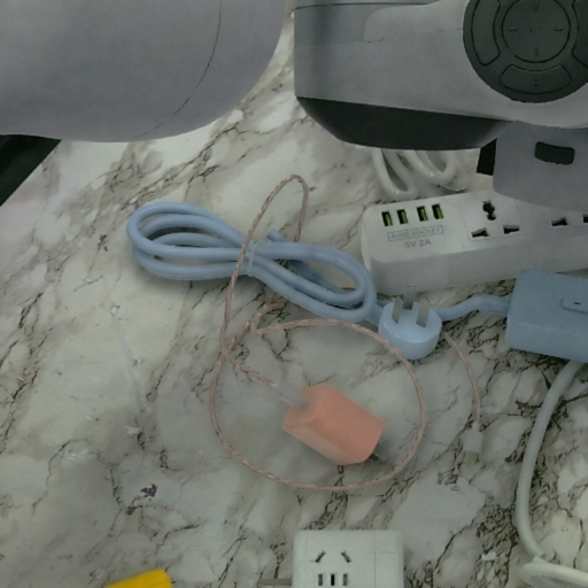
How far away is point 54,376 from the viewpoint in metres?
1.33

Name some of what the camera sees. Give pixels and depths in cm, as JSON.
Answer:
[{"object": "light blue power strip", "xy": [554, 325], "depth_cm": 129.5}, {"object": "pink charging cable", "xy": [365, 485], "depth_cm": 126.6}, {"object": "small pink plug", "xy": [332, 409], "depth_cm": 124.2}]

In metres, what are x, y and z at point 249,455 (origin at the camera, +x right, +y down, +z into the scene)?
(-0.026, 0.093, 1.288)

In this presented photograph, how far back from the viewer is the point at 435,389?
4.313ft

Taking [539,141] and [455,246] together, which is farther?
[455,246]

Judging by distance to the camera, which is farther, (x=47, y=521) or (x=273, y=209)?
(x=273, y=209)

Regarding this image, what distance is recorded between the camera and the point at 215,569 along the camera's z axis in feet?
4.05

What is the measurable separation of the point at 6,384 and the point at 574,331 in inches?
13.34

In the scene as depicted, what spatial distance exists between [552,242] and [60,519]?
34.3 centimetres

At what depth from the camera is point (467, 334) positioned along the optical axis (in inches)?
52.84

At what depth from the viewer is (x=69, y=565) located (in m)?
1.24

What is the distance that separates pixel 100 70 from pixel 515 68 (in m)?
0.27

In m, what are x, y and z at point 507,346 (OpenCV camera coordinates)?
(0.128, 0.031, 1.335)

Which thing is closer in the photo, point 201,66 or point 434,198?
point 201,66

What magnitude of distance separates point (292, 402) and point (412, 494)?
87 mm

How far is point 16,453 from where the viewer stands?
1296 mm

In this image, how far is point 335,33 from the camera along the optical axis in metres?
1.10

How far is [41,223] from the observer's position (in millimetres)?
1419
